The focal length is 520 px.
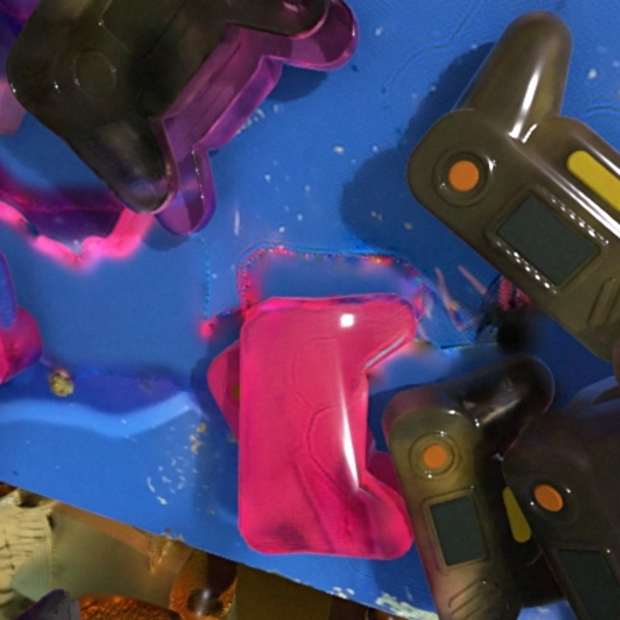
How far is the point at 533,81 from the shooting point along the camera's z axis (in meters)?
0.160

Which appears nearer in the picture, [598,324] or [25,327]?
[598,324]

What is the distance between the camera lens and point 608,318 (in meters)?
0.167

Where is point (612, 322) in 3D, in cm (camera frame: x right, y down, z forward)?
(10.3, 0.4, 16.6)

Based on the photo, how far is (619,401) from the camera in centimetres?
16.8

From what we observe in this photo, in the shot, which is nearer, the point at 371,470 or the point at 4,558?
the point at 371,470

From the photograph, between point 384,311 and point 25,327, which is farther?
point 25,327

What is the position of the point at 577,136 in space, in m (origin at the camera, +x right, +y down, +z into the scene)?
(0.087, -0.056, 0.158)

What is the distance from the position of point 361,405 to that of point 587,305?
9.7 cm

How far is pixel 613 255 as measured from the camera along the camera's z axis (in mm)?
163

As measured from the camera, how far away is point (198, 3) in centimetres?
20.2

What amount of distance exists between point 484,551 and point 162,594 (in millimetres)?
499

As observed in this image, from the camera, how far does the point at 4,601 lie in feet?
1.966

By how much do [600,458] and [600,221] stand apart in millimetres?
77

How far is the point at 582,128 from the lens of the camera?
0.520ft

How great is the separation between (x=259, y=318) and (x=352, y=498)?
85 mm

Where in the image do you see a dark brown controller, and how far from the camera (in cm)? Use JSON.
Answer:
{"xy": [562, 259], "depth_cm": 16.7}

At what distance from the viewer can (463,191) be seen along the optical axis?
0.173 metres
